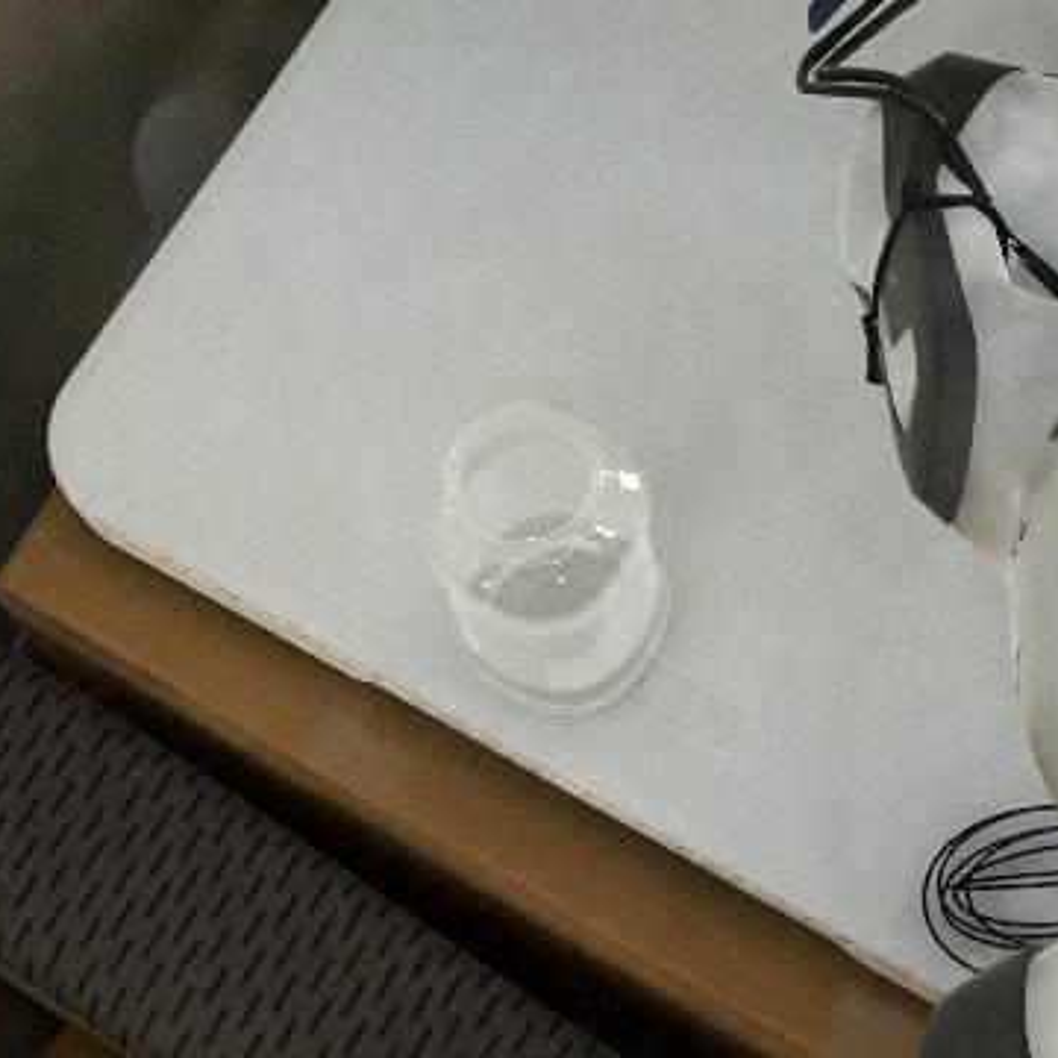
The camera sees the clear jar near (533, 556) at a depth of 4 feet.
